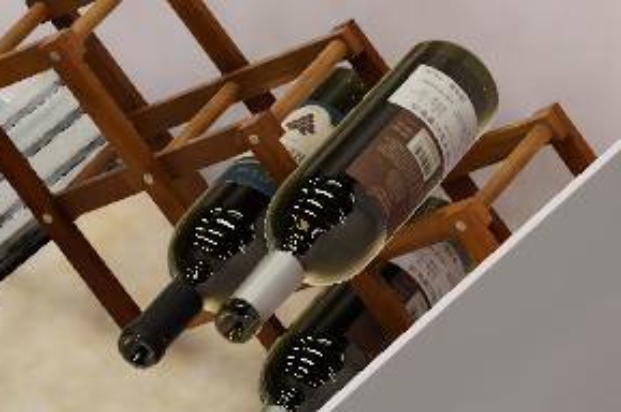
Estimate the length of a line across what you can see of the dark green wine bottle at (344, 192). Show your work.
Real span ≈ 7.5 cm
Opposite edges: (307, 157), (392, 237)
Span in pixels = √((392 − 307)² + (237 − 157)²) = 117 px
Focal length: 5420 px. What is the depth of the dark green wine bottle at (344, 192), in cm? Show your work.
Depth = focal length × real span / span in pixels = 5420 × 7.5 / 117 = 347.4 cm
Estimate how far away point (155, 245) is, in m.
3.793
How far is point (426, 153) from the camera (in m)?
3.497
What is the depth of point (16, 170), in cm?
366.9
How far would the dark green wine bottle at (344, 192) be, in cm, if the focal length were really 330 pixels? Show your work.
Depth = focal length × real span / span in pixels = 330 × 7.5 / 117 = 21.2 cm
